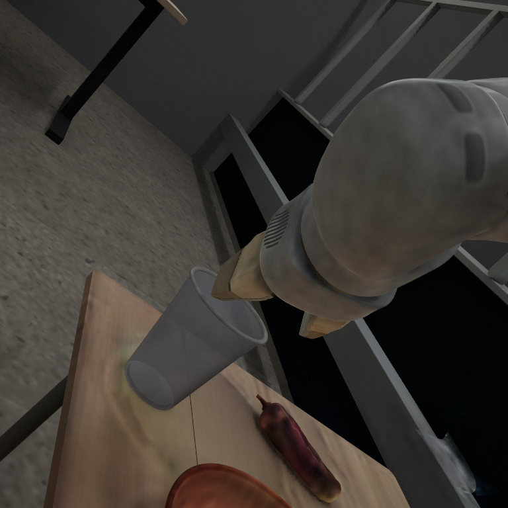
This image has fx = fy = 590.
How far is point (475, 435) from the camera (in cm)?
154.1
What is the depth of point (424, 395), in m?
1.744
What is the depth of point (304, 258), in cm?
37.8
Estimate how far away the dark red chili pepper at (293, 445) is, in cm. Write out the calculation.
Real span ≈ 15.4 cm
Opposite edges: (256, 396), (334, 499)
Span in the image = √((334 − 256)² + (499 − 396)²) = 129 px
Depth = focal length × real span / span in the image = 590 × 15.4 / 129 = 70.4 cm
